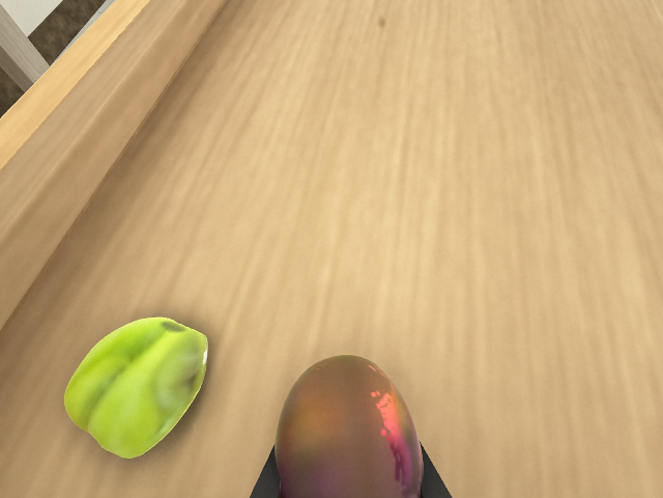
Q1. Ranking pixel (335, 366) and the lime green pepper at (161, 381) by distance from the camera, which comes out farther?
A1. The lime green pepper at (161, 381).

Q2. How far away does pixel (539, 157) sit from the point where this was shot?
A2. About 19.4 cm.

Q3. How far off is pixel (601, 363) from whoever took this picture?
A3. About 13.9 cm.

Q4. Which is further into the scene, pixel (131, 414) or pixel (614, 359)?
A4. Pixel (614, 359).

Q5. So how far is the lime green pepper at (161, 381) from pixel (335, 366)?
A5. About 7.3 cm.

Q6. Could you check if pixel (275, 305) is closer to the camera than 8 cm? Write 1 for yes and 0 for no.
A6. 0

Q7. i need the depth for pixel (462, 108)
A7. About 21.4 cm.

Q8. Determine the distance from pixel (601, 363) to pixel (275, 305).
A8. About 15.2 cm.

